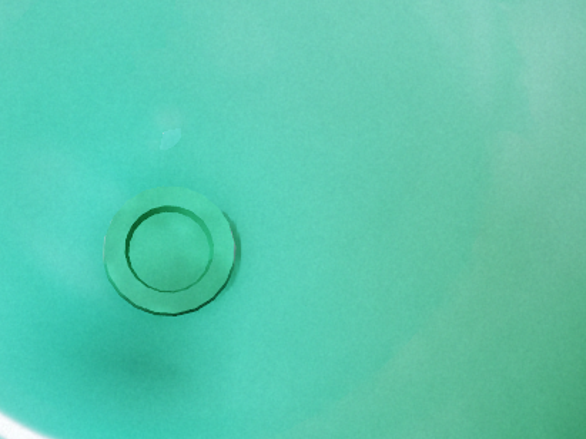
> What's the camera's distance to the surface at (x=327, y=334)? Measure in millimetres. Number only.
70
> Estimate how far from the lens the surface at (x=378, y=143) is. Measure in millimetres. Number only.
73
> How far into the scene is the surface at (x=166, y=409), counting from the camera? Measure in millimetres. Number only.
68
> Give me the range from the camera to the surface at (x=148, y=227). Measure in millimetres. Number only.
70
> What distance is the surface at (x=217, y=315) from the camera at? Measure in millimetres. Number only.
70
